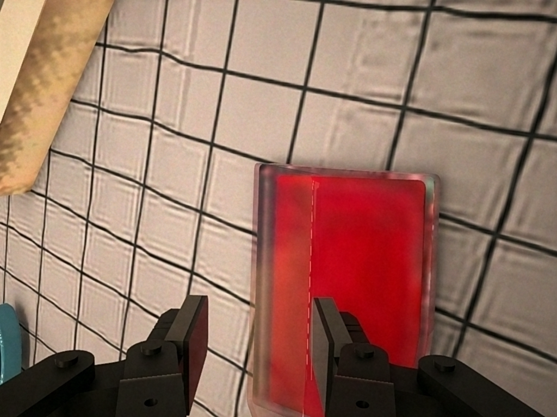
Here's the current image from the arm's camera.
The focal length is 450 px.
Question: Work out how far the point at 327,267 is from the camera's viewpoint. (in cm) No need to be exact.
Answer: 20 centimeters.

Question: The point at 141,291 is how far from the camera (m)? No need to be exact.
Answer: 0.29 meters.

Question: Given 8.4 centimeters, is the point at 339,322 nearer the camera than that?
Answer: No.

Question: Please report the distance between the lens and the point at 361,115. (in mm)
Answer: 195 millimeters.

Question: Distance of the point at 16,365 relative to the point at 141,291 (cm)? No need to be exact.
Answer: 16 centimeters.

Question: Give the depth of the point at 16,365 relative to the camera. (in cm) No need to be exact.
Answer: 36 centimeters.

